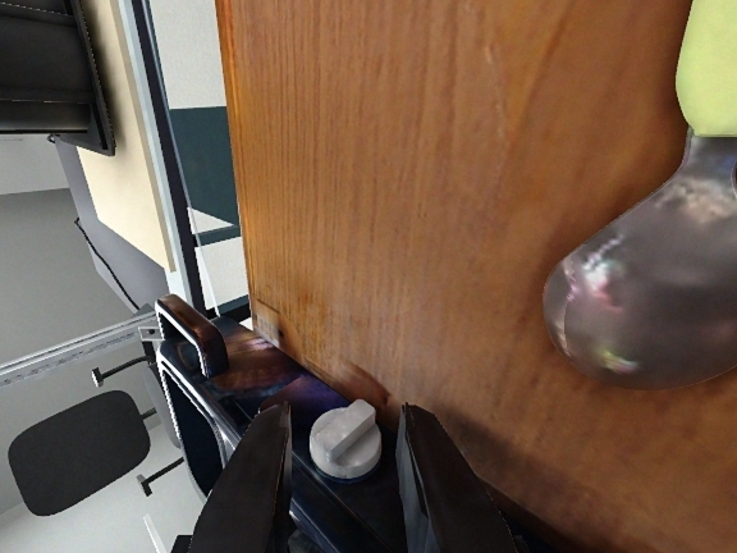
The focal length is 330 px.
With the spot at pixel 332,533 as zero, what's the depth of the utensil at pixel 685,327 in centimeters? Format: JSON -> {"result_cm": -4.2}
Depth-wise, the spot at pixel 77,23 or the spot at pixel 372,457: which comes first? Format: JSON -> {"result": "spot at pixel 372,457"}
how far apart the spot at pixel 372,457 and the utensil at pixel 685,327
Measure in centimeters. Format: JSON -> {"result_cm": 9.2}
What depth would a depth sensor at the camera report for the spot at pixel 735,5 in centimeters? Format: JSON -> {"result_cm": 4.7}
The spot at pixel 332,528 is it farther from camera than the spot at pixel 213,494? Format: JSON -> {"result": true}
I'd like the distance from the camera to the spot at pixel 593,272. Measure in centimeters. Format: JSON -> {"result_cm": 6.6}
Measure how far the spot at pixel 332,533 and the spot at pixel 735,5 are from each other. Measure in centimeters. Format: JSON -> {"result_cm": 14.2}
